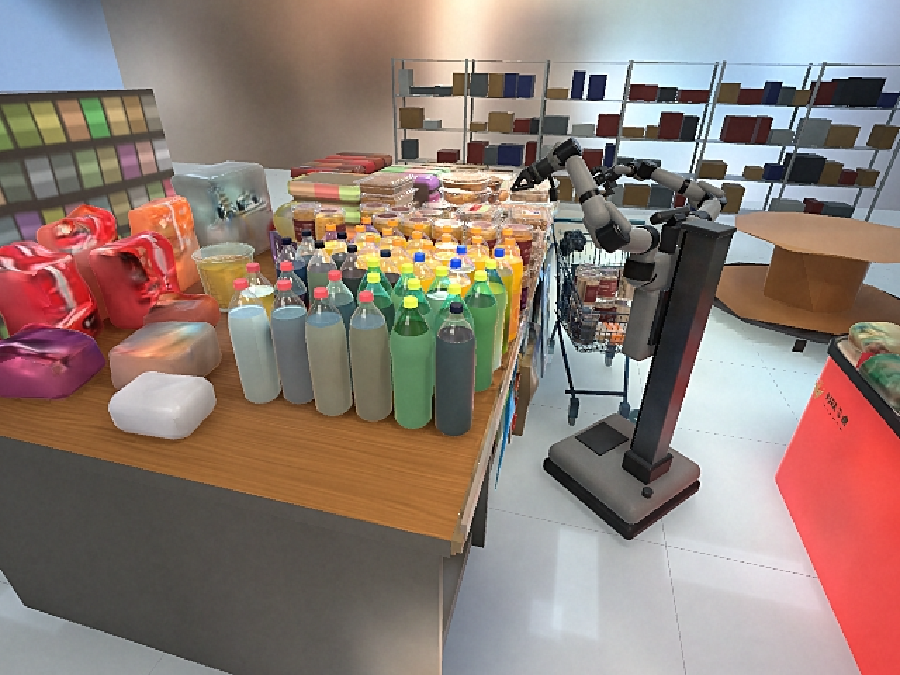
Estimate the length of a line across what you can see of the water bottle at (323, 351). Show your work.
True size ≈ 9.1 cm
Edge pixels: (308, 353), (347, 349)
Size in the image = √((347 - 308)² + (353 - 349)²) = 39 px
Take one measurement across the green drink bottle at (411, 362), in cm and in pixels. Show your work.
True size ≈ 8.9 cm
Edge pixels: (392, 362), (431, 362)
Size in the image = 431 - 392 = 39 px
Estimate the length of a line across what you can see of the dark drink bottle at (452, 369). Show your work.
True size ≈ 9.0 cm
Edge pixels: (434, 369), (474, 369)
Size in the image = 474 - 434 = 40 px
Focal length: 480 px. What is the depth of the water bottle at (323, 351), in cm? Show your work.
Depth = focal length · true size / size in the image = 480 · 9.1 / 39 = 112.0 cm
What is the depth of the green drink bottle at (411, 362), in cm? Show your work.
Depth = focal length · true size / size in the image = 480 · 8.9 / 39 = 109.5 cm
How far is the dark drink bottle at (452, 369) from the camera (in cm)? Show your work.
Depth = focal length · true size / size in the image = 480 · 9.0 / 40 = 108.0 cm
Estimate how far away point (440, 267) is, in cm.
122.5
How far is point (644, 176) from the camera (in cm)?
194.1
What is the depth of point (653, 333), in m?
1.752
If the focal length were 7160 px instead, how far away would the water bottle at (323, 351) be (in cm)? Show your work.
Depth = focal length · true size / size in the image = 7160 · 9.1 / 39 = 1670.7 cm
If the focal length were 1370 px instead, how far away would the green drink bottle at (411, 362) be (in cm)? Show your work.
Depth = focal length · true size / size in the image = 1370 · 8.9 / 39 = 312.6 cm
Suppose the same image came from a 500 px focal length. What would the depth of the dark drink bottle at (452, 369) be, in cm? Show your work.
Depth = focal length · true size / size in the image = 500 · 9.0 / 40 = 112.5 cm
